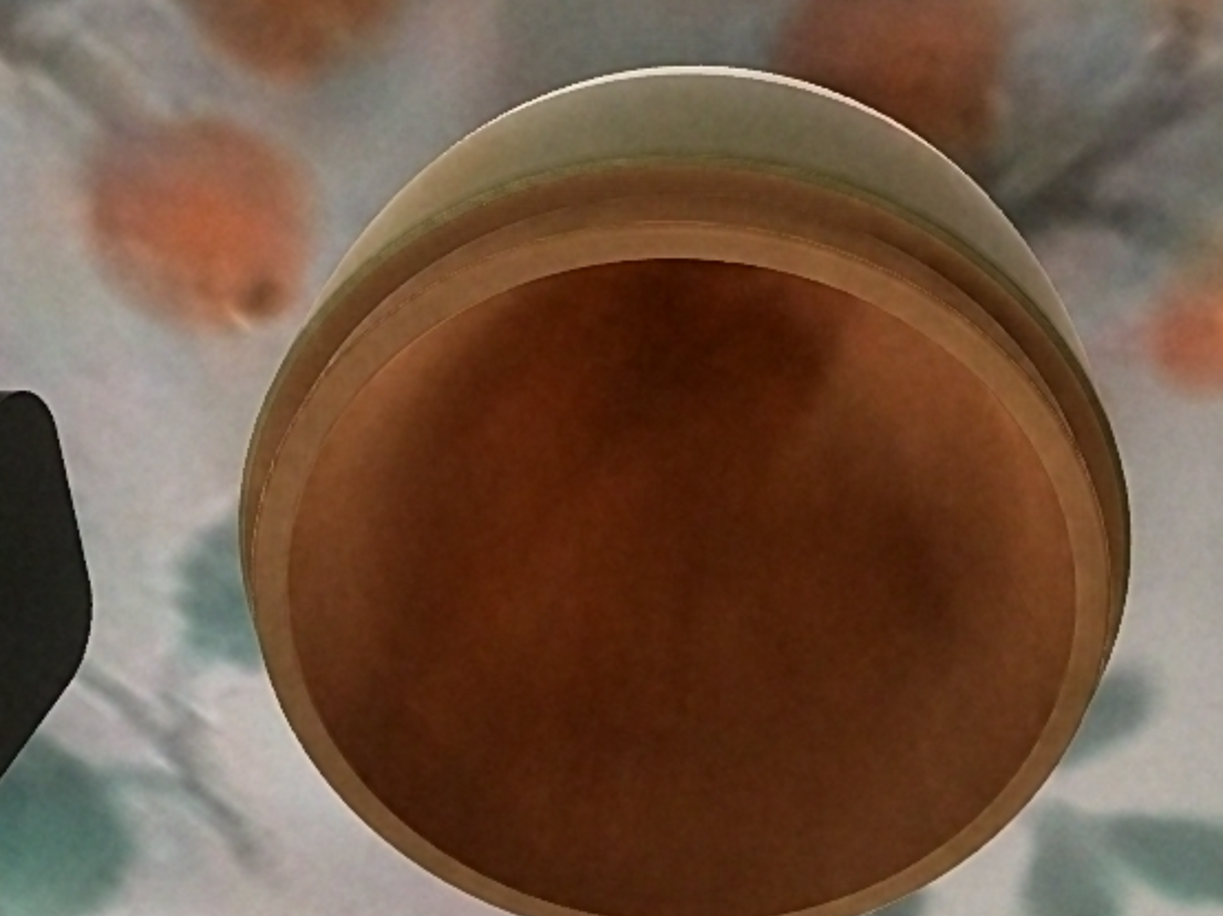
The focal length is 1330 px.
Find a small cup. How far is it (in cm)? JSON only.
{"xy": [769, 446], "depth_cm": 12.2}
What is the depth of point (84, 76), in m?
0.124
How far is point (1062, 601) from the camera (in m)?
0.081
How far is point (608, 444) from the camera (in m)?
0.120
